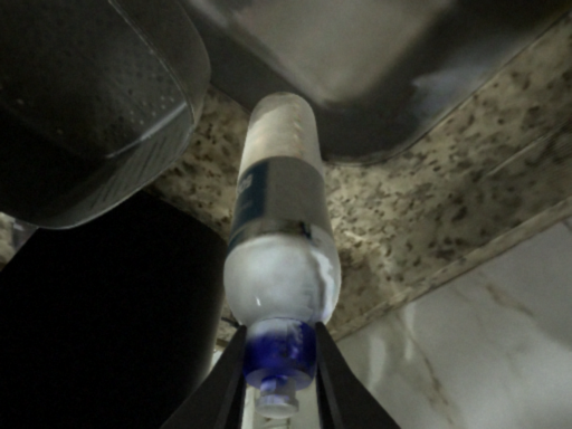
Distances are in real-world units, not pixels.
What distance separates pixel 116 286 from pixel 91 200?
80 mm

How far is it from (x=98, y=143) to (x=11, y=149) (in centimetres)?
6.8

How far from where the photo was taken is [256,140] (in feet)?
0.652

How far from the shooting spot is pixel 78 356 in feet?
0.717

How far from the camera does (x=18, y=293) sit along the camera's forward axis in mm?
220

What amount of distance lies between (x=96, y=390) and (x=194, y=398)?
18.0cm

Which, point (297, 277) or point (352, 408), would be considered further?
point (297, 277)

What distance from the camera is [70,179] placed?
29.6 centimetres

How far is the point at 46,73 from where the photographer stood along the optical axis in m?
0.267

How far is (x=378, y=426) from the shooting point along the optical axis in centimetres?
7.4

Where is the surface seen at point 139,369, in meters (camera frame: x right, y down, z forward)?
(-0.113, 0.119, 0.238)

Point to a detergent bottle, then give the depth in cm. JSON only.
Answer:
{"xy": [275, 167], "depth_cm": 16.8}

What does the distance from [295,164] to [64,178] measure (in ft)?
0.813

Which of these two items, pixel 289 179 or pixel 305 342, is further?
pixel 289 179

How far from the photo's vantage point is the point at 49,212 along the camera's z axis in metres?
0.266

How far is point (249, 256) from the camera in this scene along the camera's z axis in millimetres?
128

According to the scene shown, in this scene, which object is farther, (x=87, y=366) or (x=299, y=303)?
(x=87, y=366)

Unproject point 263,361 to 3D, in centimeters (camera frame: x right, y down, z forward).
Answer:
(-0.8, 5.1, 10.7)
